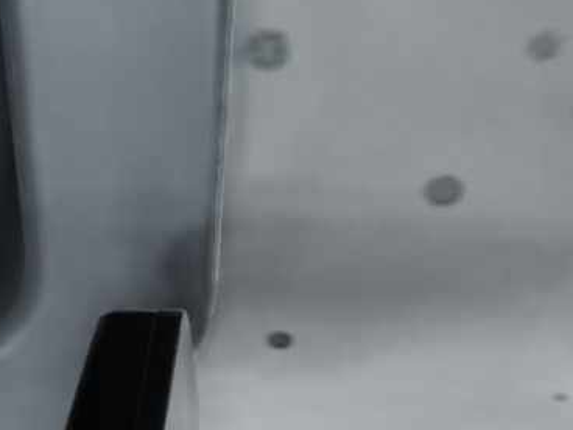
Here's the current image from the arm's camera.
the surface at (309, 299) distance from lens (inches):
3.6
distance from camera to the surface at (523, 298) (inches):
3.5
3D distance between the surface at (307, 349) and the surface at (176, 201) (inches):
0.8
